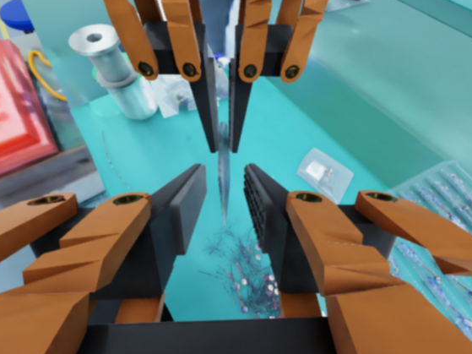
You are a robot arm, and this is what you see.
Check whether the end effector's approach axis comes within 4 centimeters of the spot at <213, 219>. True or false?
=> false
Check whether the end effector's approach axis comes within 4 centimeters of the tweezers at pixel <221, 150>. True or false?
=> true
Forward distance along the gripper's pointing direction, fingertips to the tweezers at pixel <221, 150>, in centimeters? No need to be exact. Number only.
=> 3
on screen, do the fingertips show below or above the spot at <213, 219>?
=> above
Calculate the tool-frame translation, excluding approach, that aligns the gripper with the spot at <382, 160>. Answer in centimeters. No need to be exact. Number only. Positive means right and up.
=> (25, -1)
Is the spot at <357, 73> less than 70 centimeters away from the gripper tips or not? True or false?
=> true
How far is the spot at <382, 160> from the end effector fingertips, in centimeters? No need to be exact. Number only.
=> 28
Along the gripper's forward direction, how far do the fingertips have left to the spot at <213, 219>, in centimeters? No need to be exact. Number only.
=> 8
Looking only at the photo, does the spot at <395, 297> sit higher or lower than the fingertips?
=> lower
